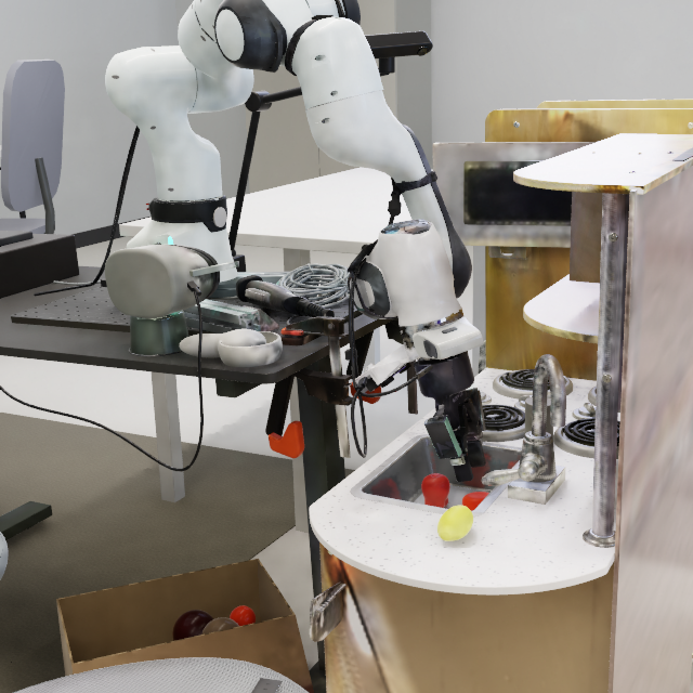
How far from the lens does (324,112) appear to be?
137.3 centimetres

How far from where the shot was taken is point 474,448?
1440 millimetres

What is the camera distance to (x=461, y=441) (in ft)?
4.535

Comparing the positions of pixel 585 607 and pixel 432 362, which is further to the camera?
pixel 432 362

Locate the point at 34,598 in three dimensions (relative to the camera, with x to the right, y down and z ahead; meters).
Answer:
(-0.674, 0.543, 2.242)

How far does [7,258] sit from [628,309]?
136.4 cm

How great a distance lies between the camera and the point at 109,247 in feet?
6.079

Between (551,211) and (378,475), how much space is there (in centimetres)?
57.8

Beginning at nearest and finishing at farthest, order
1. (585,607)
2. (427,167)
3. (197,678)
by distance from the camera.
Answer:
(197,678) < (585,607) < (427,167)

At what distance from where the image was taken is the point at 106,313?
1.806m

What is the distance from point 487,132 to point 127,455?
1.674m

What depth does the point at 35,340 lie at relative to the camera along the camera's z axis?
5.571 ft

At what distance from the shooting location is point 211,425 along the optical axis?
3.257m

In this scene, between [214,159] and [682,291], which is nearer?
[682,291]

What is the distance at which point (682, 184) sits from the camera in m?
1.292

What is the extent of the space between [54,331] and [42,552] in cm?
89.3

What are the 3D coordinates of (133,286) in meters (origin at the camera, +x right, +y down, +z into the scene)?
(-0.315, -0.089, 1.537)
